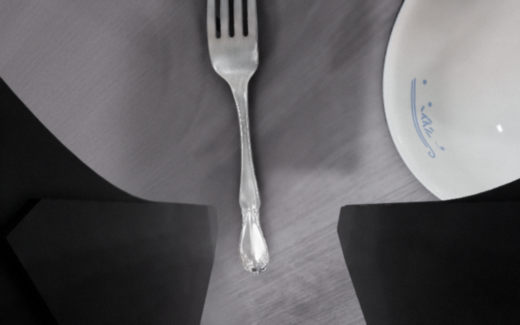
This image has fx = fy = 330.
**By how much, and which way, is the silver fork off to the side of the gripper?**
Left: 2.1 cm.

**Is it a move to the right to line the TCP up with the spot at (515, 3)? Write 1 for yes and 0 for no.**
1

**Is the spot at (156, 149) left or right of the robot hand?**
Left.

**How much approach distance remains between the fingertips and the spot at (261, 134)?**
About 7.3 cm.

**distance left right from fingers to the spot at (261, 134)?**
Left: 0.6 cm.

